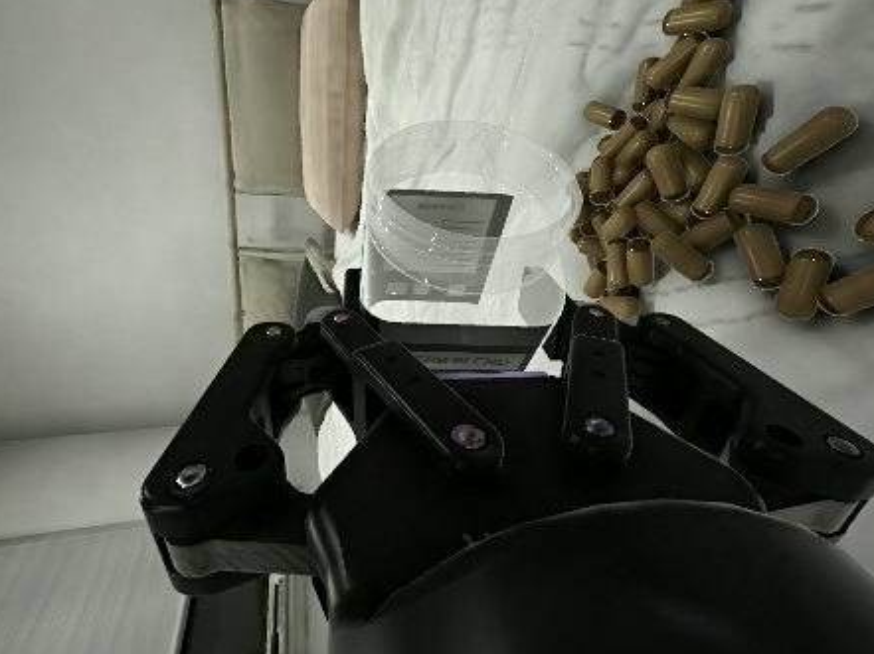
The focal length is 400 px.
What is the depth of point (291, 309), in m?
1.69
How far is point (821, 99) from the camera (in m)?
0.14
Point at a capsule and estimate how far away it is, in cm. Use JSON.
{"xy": [748, 240], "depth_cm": 15.9}
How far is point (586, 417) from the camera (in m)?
0.08
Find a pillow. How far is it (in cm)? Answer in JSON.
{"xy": [329, 56], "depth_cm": 106.4}
